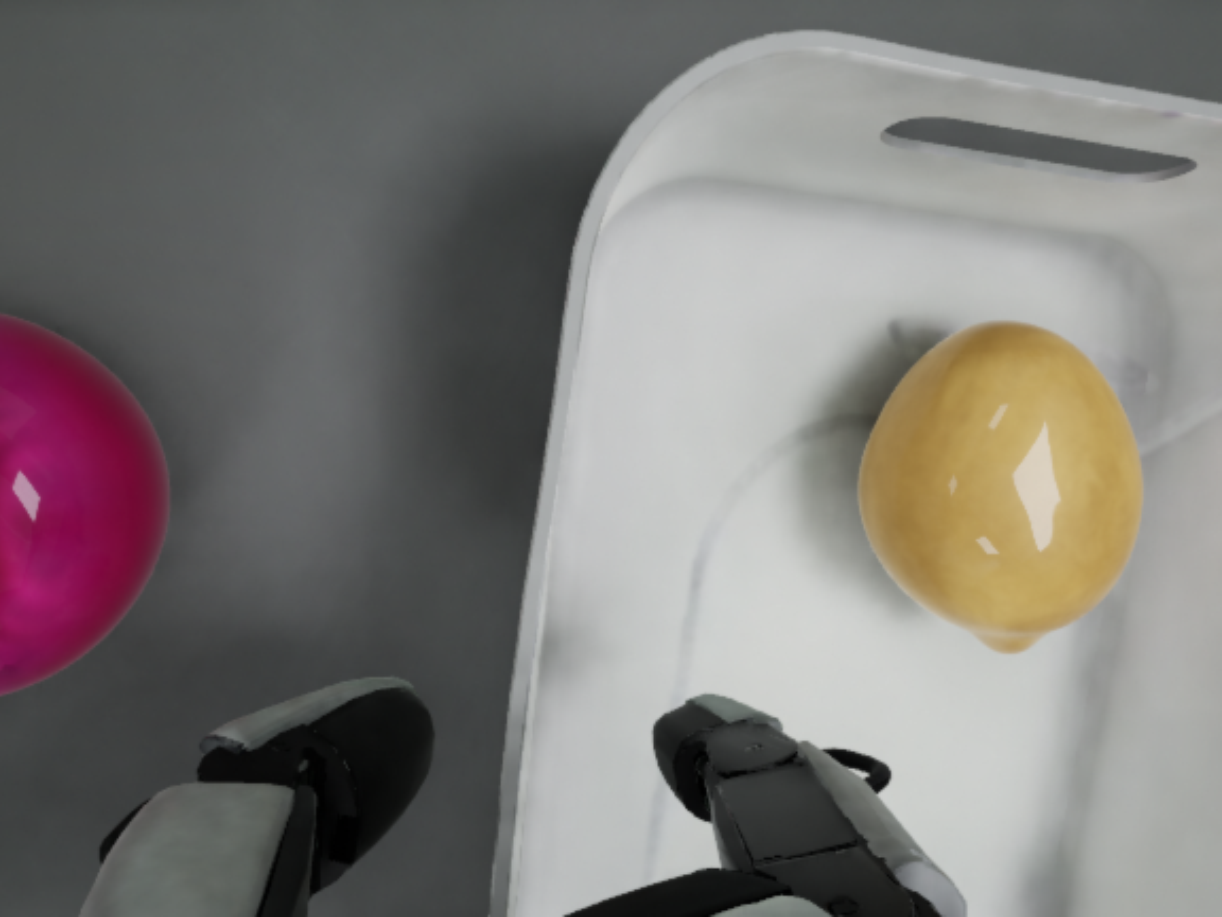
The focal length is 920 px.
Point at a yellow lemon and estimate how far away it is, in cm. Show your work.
Position in the image: (1006, 434)
Edges: (901, 380), (1111, 589)
Apparent span = √((1111 - 901)² + (589 - 380)²) = 296 px
Physical span ≈ 7.0 cm
Distance from the camera = focal length · physical span / apparent span = 920 · 7.0 / 296 = 21.8 cm
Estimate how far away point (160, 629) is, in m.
0.241
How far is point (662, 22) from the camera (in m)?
0.239
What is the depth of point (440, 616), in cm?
25.4
